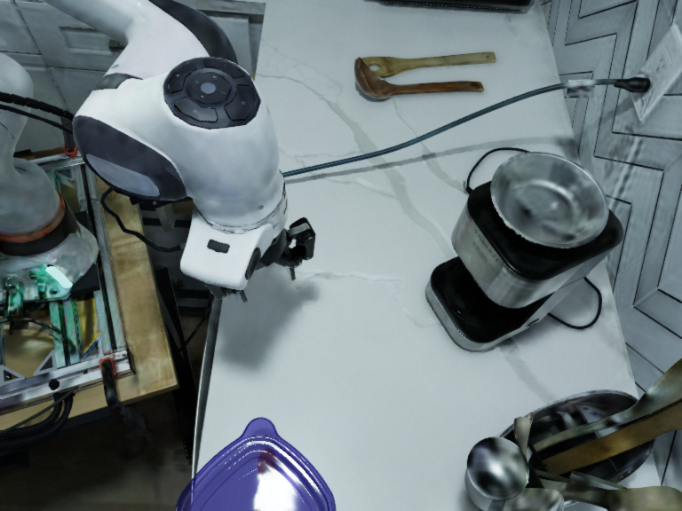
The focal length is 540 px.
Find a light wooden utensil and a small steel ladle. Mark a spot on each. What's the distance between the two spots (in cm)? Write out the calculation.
Light wooden utensil: at (387, 68), depth ≈ 109.6 cm
Small steel ladle: at (502, 463), depth ≈ 55.3 cm
Offset in the image plane ≈ 60.3 cm
Depth offset = 109.6 - 55.3 = 54.3 cm
Total distance = sqrt(offset in the image plane^2 + depth offset^2) = sqrt(60.3^2 + 54.3^2) = 81.1 cm
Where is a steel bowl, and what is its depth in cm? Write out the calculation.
Position in the image: (540, 212)
Edges: (491, 191), (608, 208)
Size in pixels = sqrt((608 - 491)^2 + (208 - 191)^2) = 118 px
Real size ≈ 13.5 cm
Distance = focal length * real size / size in pixels = 540 * 13.5 / 118 = 61.8 cm
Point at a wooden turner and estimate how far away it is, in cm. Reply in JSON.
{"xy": [642, 428], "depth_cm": 61.9}
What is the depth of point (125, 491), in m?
1.51
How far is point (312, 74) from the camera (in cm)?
108.1
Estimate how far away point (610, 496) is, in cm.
52.8
